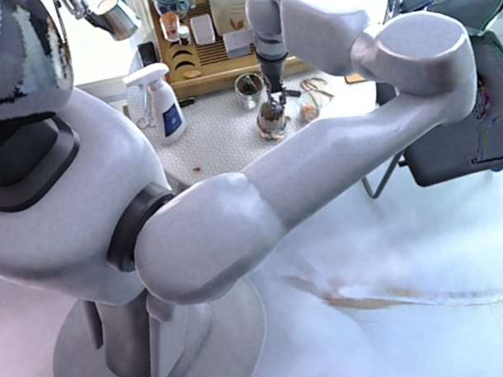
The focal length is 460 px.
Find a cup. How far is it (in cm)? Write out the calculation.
Position in the image: (251, 86)
Endpoints: (249, 73), (249, 109)
Size in pixels = 109 - 73 = 36 px
Real size ≈ 9.3 cm
Distance = focal length * real size / size in pixels = 460 * 9.3 / 36 = 118.8 cm
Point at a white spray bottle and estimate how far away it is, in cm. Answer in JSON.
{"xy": [176, 121], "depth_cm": 109.2}
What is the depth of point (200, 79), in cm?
115.6
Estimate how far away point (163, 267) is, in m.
0.435
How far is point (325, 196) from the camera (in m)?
0.489
